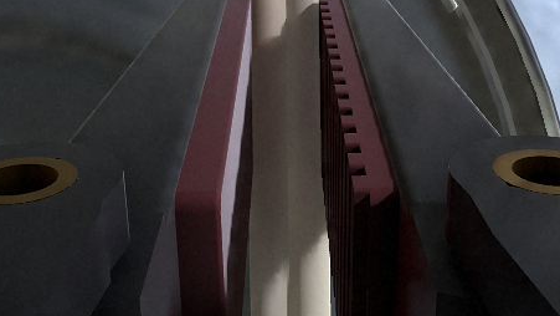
Pixel (313, 285) lies at roughly 110 millimeters from the camera.
The distance of pixel (313, 285) from pixel (352, 34) is about 34 millimeters.
Pixel (307, 184) lies at a distance from pixel (291, 245) of about 8 millimeters.
The 3D distance between pixel (365, 5) and pixel (307, 95) comes to 15 millimeters.
The estimated depth of pixel (307, 95) from the camera is 112 millimeters.
The camera depth at pixel (307, 184) is 111 millimeters.
Between pixel (462, 30) and pixel (365, 5), the greater distance from the camera belongs to pixel (462, 30).
Along the camera's viewing axis, pixel (291, 245) is 112 millimeters out.
